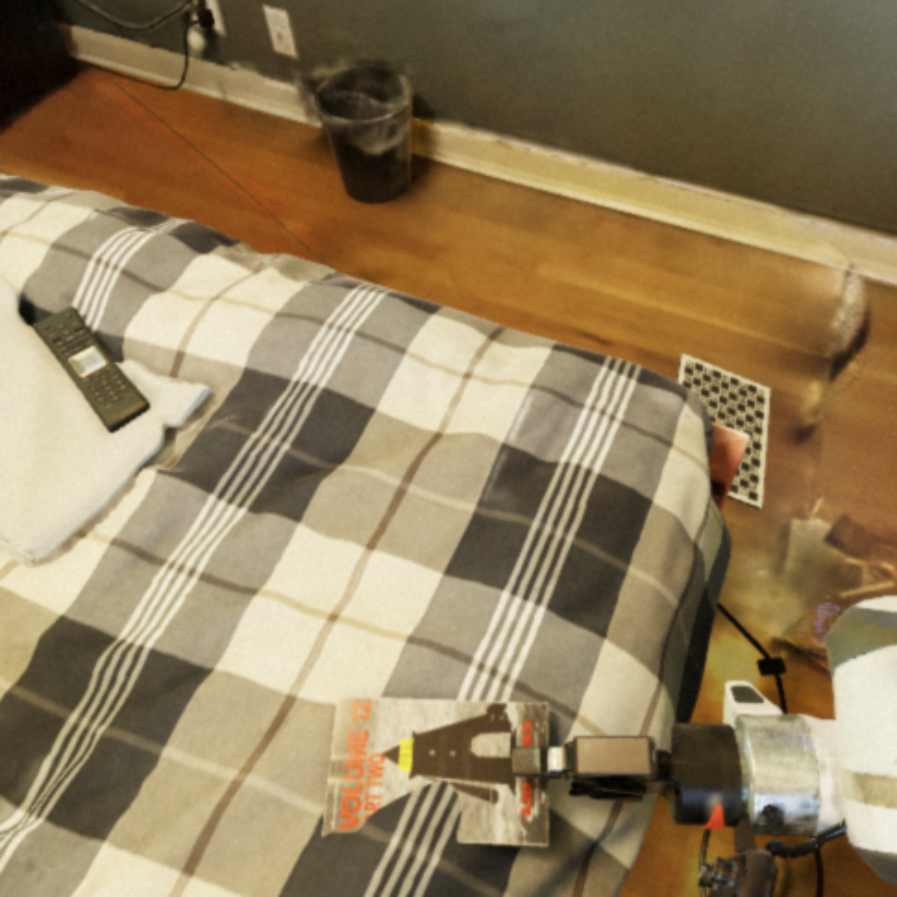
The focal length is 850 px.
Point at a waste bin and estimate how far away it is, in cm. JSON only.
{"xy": [359, 147], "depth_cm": 196.9}
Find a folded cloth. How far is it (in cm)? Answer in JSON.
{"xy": [19, 483], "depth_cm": 83.5}
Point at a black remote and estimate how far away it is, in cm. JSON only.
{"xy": [100, 381], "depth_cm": 92.5}
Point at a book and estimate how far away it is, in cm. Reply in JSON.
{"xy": [396, 757], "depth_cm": 67.0}
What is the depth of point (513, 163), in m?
2.123
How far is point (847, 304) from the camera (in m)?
1.869
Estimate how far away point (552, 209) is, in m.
2.086
